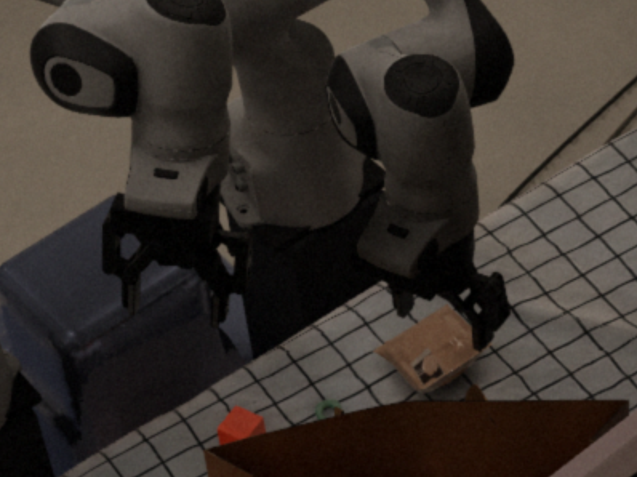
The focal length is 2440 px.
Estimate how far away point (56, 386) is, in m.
2.86
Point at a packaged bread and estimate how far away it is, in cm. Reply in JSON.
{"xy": [431, 367], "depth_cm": 263.9}
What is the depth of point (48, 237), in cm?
287.8
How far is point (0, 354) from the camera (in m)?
2.71
